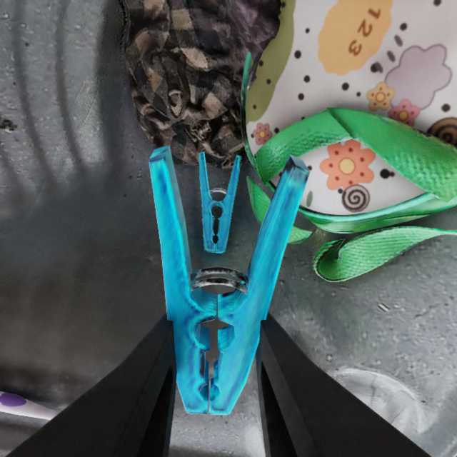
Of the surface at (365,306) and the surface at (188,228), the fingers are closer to the surface at (365,306).
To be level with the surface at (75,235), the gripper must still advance 0.18 metres.
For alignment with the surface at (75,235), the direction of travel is left.
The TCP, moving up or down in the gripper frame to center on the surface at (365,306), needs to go 0.09 metres down.
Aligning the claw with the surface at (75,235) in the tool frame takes 0.12 metres to the left and 0.07 metres down.
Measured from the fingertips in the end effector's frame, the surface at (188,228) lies 0.03 metres to the left, 0.08 metres down and 0.20 metres forward.
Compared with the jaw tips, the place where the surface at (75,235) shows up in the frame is higher.
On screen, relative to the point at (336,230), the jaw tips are lower.
